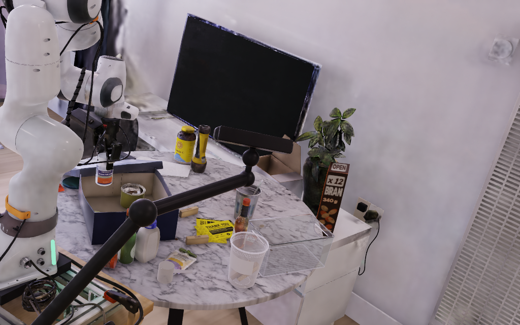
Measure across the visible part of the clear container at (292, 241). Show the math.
Physical span ≈ 19.3 cm
Opposite edges: (288, 215), (297, 271)
Span in the image = √((297 − 288)² + (271 − 215)²) = 57 px
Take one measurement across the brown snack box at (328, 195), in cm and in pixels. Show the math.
Physical span ≈ 9.0 cm
Opposite edges: (321, 194), (342, 199)
Span in the image = √((342 − 321)² + (199 − 194)²) = 22 px
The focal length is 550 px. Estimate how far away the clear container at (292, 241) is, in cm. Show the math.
Distance from the camera = focal length × physical span ÷ span in the image = 550 × 19.3 ÷ 57 = 186.2 cm
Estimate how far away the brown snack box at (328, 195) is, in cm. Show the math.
Distance from the camera = focal length × physical span ÷ span in the image = 550 × 9.0 ÷ 22 = 225.0 cm
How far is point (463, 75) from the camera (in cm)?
225.3
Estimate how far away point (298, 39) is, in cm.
278.5
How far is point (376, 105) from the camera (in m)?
2.549
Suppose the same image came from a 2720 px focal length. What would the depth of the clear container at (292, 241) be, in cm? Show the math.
Distance from the camera = focal length × physical span ÷ span in the image = 2720 × 19.3 ÷ 57 = 921.0 cm
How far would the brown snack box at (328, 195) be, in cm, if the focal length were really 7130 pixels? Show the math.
Distance from the camera = focal length × physical span ÷ span in the image = 7130 × 9.0 ÷ 22 = 2916.8 cm
